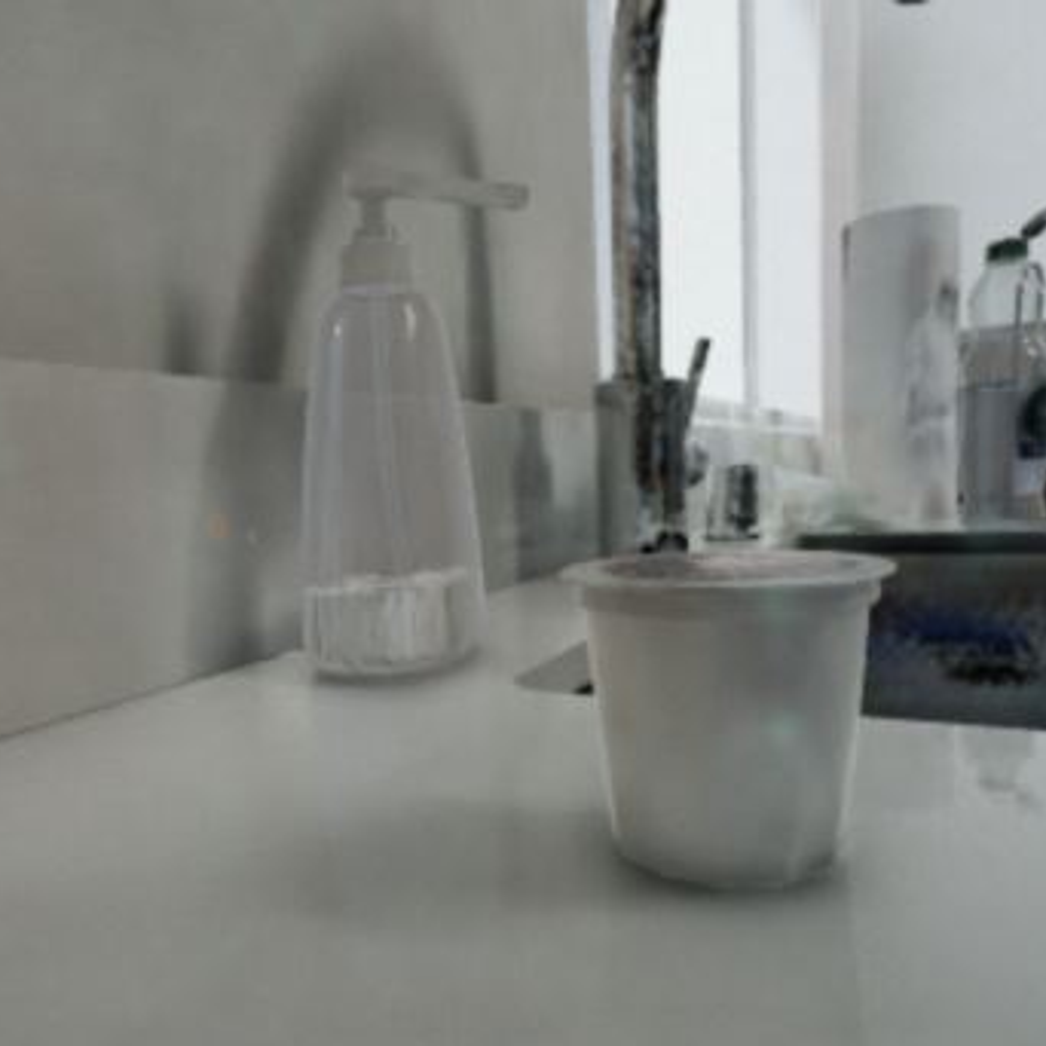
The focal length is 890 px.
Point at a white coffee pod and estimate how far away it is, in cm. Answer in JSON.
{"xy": [778, 631], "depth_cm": 12.2}
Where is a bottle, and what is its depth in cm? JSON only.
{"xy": [1020, 466], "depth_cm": 67.5}
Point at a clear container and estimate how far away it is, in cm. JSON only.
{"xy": [393, 533], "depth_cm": 28.2}
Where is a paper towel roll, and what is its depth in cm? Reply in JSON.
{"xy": [903, 270], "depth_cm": 80.4}
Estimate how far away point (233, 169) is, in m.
0.350
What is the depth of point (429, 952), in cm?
12.0
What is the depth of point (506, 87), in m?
0.555
